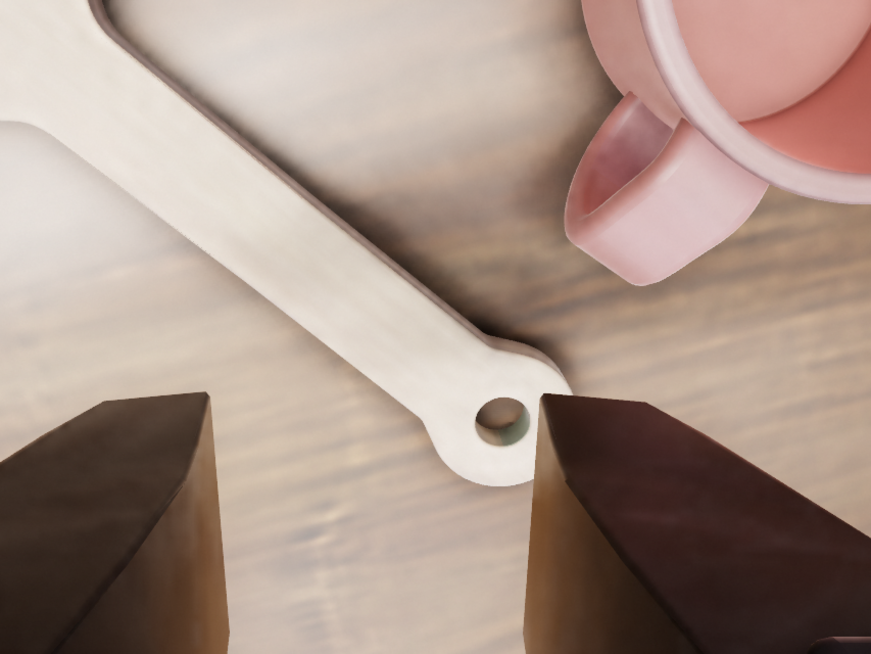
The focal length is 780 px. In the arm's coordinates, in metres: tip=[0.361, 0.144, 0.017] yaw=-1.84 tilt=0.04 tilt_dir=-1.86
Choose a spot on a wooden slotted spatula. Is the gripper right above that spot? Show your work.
Wooden slotted spatula: pixel (0, 57)
Spot straight below the gripper: (372, 316)
Gap right in the picture ~ -0.052 m
Gap up in the picture ~ 0.039 m
Picture right, in the arm's axes = (cos(yaw), sin(yaw)) = (cos(-1.84), sin(-1.84)) = (-0.266, -0.964)
Picture up, in the arm's axes = (-sin(yaw), cos(yaw)) = (0.964, -0.266)
Move = gap right * picture right + gap up * picture up = -0.052 * (-0.266, -0.964) + 0.039 * (0.964, -0.266) = (0.051, 0.040) m
Target = tip + move = (0.361, 0.144) + (0.051, 0.040) = (0.412, 0.184) m
Distance to move = sqrt(0.051**2 + 0.040**2) = 0.065 m
Lined up (within 0.02 m)? 0.065 >= 0.02, so no
